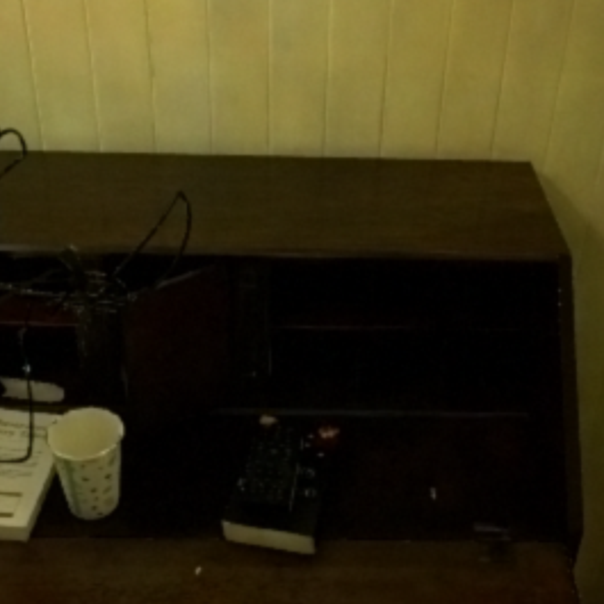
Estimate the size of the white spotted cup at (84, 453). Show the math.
True span ≈ 12.8 cm
Edge pixels: (84, 407), (84, 516)
Span in pixels = 516 - 407 = 109 px
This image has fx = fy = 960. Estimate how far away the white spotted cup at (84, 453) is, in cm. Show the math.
Distance = focal length · true span / span in pixels = 960 · 12.8 / 109 = 112.7 cm
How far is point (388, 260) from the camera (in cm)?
119.5
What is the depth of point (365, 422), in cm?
130.6
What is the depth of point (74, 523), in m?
1.140
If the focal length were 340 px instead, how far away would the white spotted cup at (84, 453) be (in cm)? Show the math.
Distance = focal length · true span / span in pixels = 340 · 12.8 / 109 = 39.9 cm
